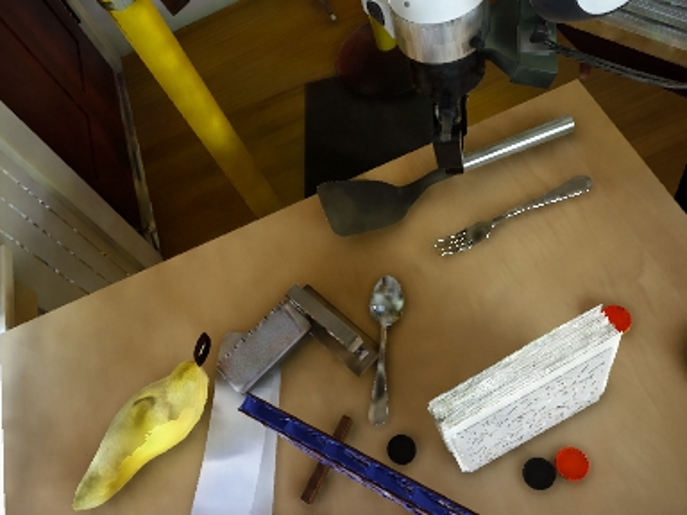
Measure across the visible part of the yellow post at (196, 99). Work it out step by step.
Real size ~ 6.1 cm
Endpoints: (180, 111), (209, 90)
Size in pixels = sqrt((209 - 180)**2 + (111 - 90)**2) = 36 px
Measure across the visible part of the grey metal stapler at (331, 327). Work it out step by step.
Real size ~ 13.4 cm
Endpoints: (289, 289), (371, 364)
Size in pixels = sqrt((371 - 289)**2 + (364 - 289)**2) = 111 px
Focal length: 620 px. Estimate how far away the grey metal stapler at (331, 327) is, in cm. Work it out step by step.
Distance from the camera = focal length * real size / size in pixels = 620 * 13.4 / 111 = 74.8 cm
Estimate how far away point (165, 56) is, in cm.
97.4
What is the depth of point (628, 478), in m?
0.60
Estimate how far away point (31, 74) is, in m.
1.58
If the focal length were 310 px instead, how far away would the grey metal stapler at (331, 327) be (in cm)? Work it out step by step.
Distance from the camera = focal length * real size / size in pixels = 310 * 13.4 / 111 = 37.4 cm
